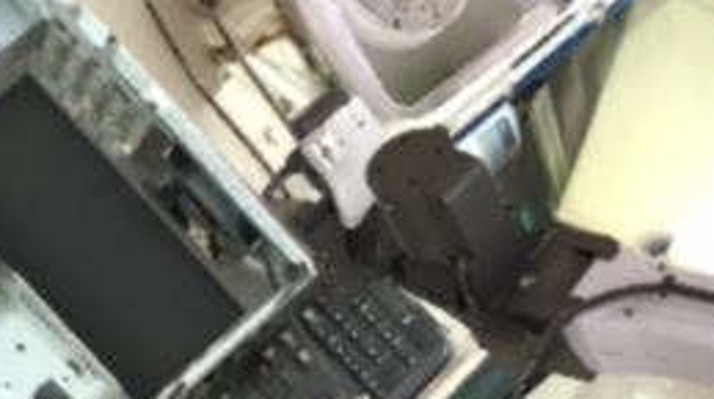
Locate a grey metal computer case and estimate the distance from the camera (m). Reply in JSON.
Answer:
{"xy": [53, 301], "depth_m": 1.005}

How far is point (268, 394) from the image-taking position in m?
1.122

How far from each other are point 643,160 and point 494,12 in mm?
695

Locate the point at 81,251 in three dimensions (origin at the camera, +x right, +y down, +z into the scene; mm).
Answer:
(-191, 36, 1019)

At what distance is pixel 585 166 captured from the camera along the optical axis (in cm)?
178.9

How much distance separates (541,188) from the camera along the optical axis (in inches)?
73.42

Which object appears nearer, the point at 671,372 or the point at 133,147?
the point at 671,372

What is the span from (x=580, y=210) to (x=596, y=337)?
949 mm

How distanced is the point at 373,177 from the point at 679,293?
0.195m

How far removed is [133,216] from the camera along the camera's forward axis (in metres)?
1.037

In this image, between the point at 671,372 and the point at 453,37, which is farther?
the point at 453,37

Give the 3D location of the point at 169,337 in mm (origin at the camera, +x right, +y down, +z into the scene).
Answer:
(-130, 96, 1023)

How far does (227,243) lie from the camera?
38.42 inches

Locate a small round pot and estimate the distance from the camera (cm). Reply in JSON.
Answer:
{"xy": [362, 17], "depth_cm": 109.8}

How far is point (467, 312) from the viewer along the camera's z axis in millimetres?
894

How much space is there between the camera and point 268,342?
44.72 inches

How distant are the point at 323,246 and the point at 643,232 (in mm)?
895

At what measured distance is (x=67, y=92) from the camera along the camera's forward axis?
99.8 centimetres

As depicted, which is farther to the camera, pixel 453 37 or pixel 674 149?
pixel 674 149
